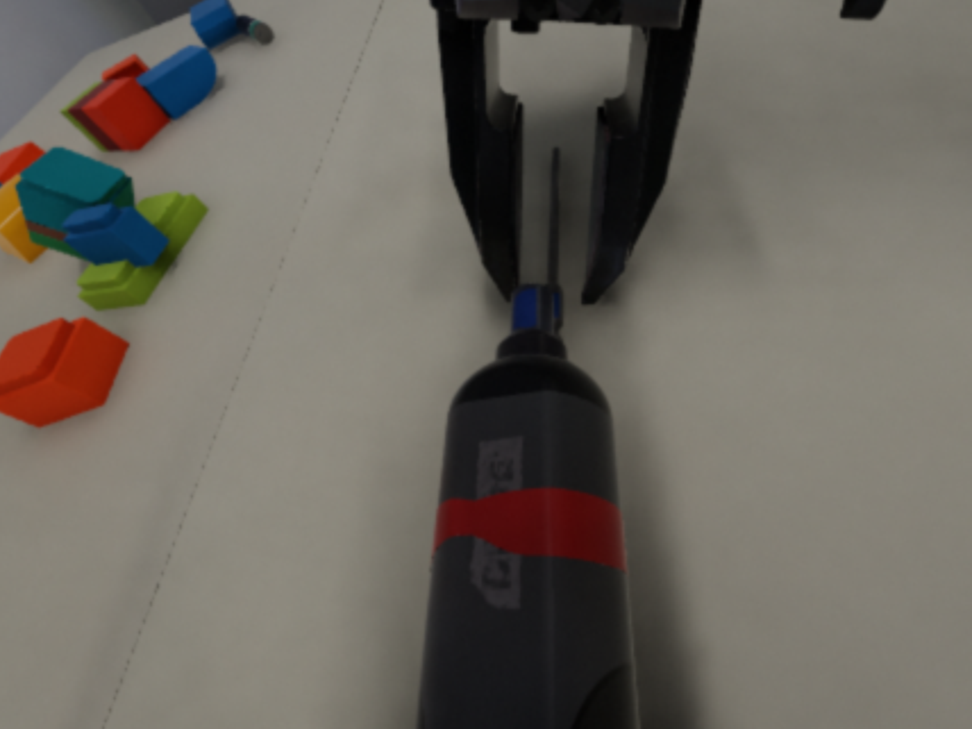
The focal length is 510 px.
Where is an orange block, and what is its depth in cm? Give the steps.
Pixel: (87, 359)
Endpoints: (31, 424), (74, 320)
Size in pixels = sqrt((74 - 31)^2 + (424 - 320)^2) = 113 px
Real size: about 4.4 cm
Distance from the camera = focal length * real size / size in pixels = 510 * 4.4 / 113 = 19.9 cm
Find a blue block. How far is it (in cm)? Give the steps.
Pixel: (180, 89)
Endpoints: (154, 99), (213, 60)
Size in pixels = sqrt((213 - 154)^2 + (99 - 60)^2) = 71 px
Real size: about 4.8 cm
Distance from the camera = focal length * real size / size in pixels = 510 * 4.8 / 71 = 34.5 cm
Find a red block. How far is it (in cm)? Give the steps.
Pixel: (135, 112)
Endpoints: (90, 86), (142, 147)
Size in pixels = sqrt((142 - 90)^2 + (147 - 86)^2) = 80 px
Real size: about 5.1 cm
Distance from the camera = focal length * real size / size in pixels = 510 * 5.1 / 80 = 32.5 cm
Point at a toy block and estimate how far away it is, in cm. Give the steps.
Pixel: (126, 241)
Endpoints: (133, 206), (149, 297)
Size in pixels = sqrt((149 - 133)^2 + (297 - 206)^2) = 92 px
Real size: about 4.0 cm
Distance from the camera = focal length * real size / size in pixels = 510 * 4.0 / 92 = 22.2 cm
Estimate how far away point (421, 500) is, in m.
0.13
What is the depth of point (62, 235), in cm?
24.4
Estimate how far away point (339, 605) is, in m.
0.12
